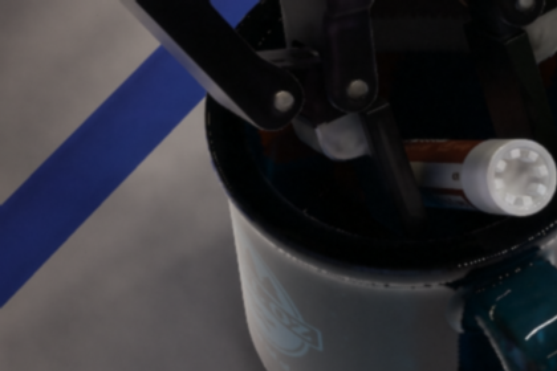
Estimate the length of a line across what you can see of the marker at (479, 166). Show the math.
Real size ≈ 1.7 cm
Edge pixels: (479, 140), (479, 210)
Size in the image = 210 - 140 = 70 px
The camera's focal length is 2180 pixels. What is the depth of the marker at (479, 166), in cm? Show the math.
Distance from the camera = focal length · real size / size in the image = 2180 · 1.7 / 70 = 52.9 cm
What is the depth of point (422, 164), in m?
0.548
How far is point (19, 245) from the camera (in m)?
0.628
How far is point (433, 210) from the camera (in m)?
0.617
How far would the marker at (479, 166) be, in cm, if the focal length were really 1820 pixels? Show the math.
Distance from the camera = focal length · real size / size in the image = 1820 · 1.7 / 70 = 44.2 cm
